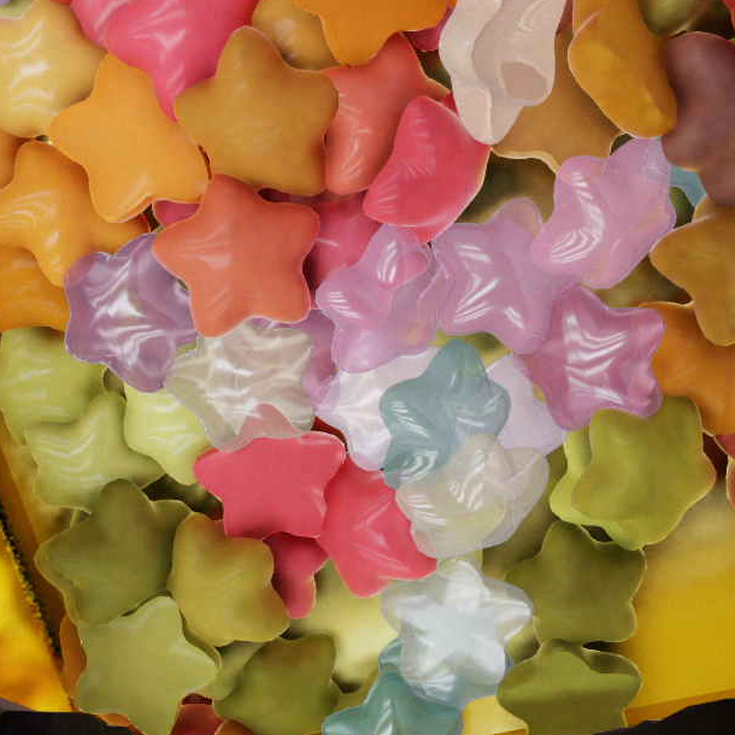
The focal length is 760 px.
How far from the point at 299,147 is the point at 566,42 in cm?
3.4

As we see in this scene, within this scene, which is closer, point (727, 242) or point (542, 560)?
point (727, 242)

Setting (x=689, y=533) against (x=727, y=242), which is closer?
(x=727, y=242)

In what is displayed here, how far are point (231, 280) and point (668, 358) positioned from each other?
2.19 inches

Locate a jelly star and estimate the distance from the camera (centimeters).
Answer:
[486, 616], 10.3 centimeters

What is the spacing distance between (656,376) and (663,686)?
51 mm

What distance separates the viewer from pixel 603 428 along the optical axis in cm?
9.4

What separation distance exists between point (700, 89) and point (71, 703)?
0.124m

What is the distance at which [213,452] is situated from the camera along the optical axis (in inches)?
3.97

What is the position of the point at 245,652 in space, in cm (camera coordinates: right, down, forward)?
(-1.8, 4.1, 11.1)

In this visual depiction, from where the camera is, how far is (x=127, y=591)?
101mm

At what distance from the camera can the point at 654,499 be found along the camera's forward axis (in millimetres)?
93

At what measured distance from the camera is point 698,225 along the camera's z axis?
0.085 m

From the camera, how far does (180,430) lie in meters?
0.101

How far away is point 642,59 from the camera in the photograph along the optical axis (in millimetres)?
82

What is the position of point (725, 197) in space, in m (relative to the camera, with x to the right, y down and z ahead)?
(0.040, -0.019, 0.085)

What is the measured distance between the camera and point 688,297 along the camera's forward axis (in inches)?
4.05
